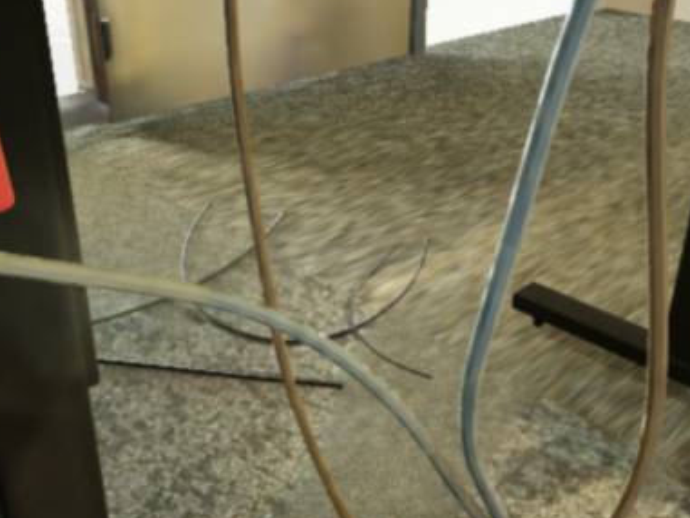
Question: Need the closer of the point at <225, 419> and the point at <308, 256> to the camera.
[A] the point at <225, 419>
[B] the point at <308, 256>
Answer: A

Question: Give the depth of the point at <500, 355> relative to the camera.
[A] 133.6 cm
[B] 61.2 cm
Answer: A

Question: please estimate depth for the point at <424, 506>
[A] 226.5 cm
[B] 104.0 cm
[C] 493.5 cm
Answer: B

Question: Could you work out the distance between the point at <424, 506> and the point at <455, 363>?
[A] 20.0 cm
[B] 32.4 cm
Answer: B

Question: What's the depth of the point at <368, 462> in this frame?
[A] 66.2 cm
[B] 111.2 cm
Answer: B

